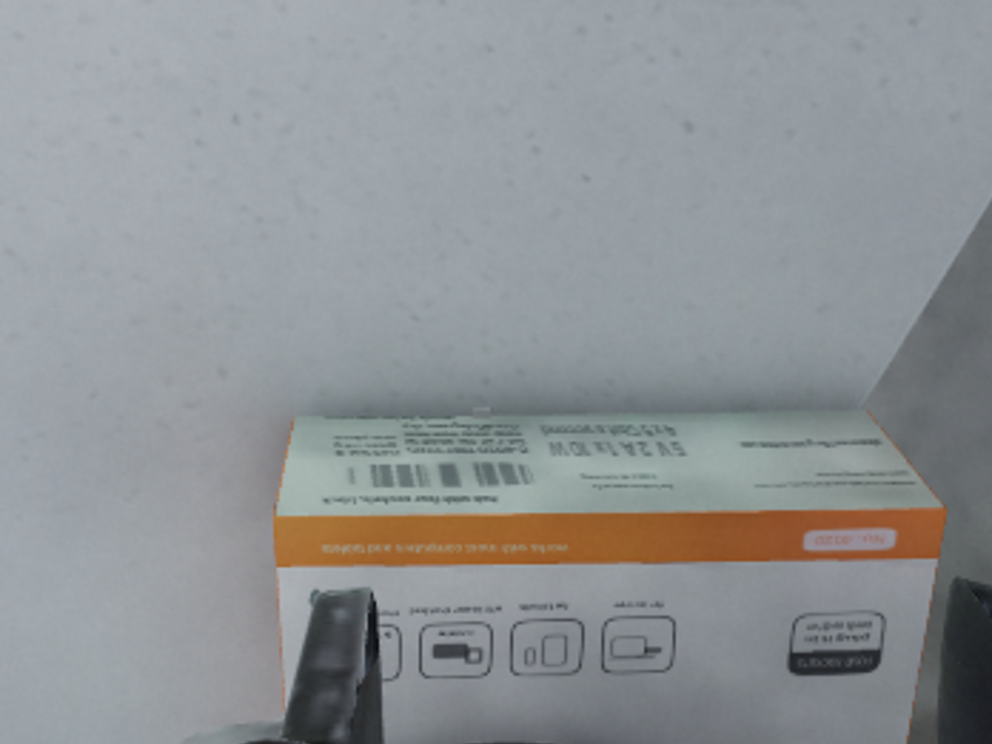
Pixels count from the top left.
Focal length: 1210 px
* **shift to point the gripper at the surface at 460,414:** 2.1 cm left, 0.1 cm up.
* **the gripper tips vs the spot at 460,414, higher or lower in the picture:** Lower.
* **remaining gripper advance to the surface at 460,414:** 10.2 cm.
